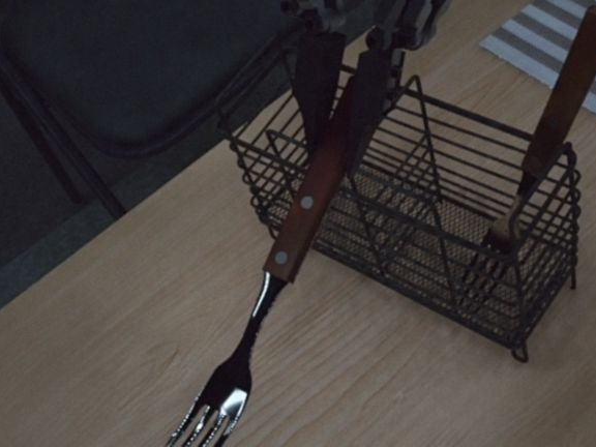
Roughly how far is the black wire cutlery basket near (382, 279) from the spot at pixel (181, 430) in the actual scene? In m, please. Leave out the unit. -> 0.217
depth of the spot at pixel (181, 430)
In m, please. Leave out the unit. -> 0.380
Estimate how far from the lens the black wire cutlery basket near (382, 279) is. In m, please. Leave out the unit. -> 0.563
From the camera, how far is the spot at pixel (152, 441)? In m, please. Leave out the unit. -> 0.572
